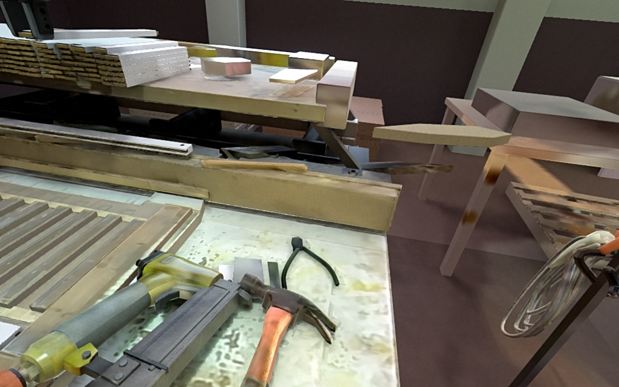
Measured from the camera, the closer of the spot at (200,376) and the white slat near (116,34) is the spot at (200,376).
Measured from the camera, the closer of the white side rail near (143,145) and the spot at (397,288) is the white side rail near (143,145).
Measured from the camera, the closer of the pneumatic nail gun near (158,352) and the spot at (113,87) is the pneumatic nail gun near (158,352).
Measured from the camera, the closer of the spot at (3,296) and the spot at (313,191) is the spot at (3,296).
